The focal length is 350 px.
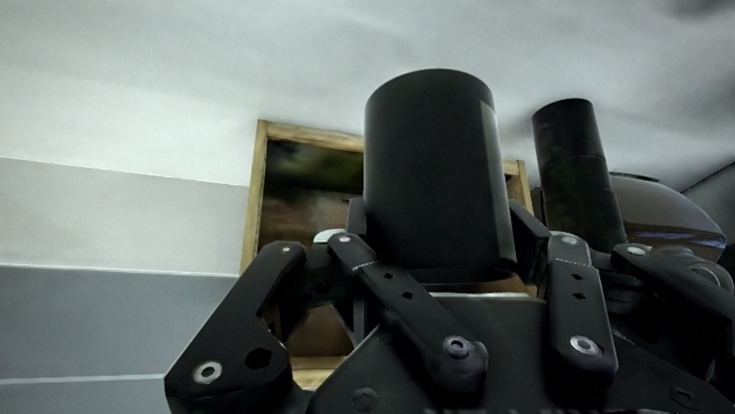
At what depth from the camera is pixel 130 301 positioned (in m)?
0.362

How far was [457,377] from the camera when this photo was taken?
65mm

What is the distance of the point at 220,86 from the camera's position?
24.4 cm

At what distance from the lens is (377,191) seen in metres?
0.143

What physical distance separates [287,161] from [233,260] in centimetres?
14.0

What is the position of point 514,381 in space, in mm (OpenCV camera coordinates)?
(29, 35, 70)

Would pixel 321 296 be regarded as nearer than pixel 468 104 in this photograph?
Yes

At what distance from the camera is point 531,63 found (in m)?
0.222

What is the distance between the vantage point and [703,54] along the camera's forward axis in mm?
214

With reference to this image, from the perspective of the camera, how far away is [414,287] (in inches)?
3.46

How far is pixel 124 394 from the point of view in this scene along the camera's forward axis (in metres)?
0.338

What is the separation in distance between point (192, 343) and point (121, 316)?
359 mm

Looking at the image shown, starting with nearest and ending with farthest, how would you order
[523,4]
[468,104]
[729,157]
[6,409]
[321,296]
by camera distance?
[321,296] < [468,104] < [523,4] < [6,409] < [729,157]

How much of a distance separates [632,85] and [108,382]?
505 millimetres

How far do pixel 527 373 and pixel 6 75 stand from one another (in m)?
0.339

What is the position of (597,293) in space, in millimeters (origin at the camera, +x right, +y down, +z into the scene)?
(56, 21, 86)

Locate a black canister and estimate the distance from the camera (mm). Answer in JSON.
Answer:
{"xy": [413, 208], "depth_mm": 129}

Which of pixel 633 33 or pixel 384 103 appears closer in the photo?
pixel 384 103
